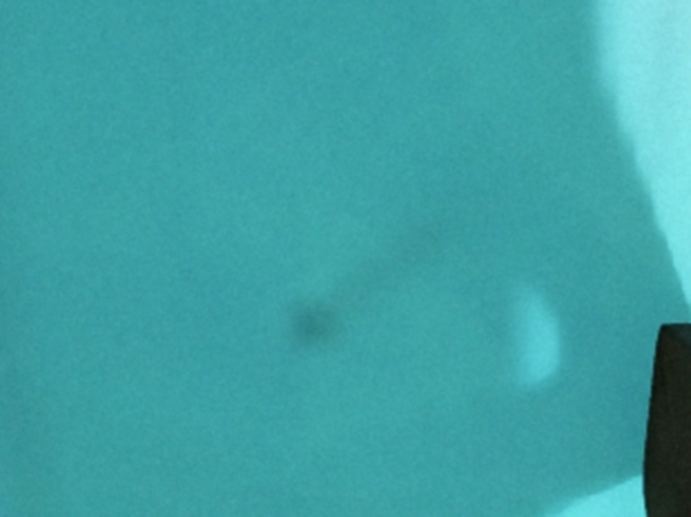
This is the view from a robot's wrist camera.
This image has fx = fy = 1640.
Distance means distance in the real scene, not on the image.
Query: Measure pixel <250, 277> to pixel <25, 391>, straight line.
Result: 19 mm
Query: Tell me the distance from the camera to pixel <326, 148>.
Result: 109 mm
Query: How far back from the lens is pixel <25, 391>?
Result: 119 mm
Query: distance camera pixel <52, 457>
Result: 122 mm
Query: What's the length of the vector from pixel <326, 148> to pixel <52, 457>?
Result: 33 mm
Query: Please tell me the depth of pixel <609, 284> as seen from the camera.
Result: 115 mm
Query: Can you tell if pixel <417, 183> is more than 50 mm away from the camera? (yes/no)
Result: yes
